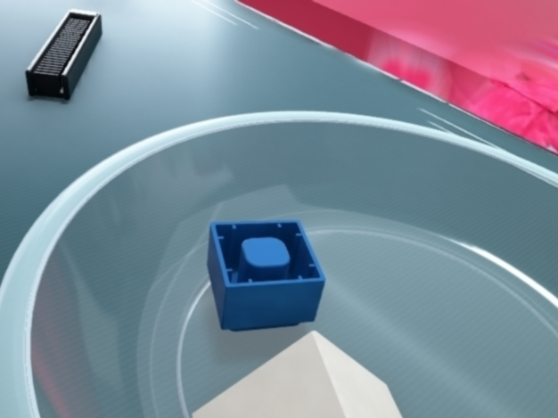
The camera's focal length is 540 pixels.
- If you stretched a string from the triangle block at 332,408 straight to the blue building block at 247,266, how long would it be?
- About 6.1 cm.
- What's the blue building block at 247,266's width?
- About 4.0 cm.
- Could you check which is nearer to the camera, the triangle block at 332,408 or the blue building block at 247,266?
- The triangle block.
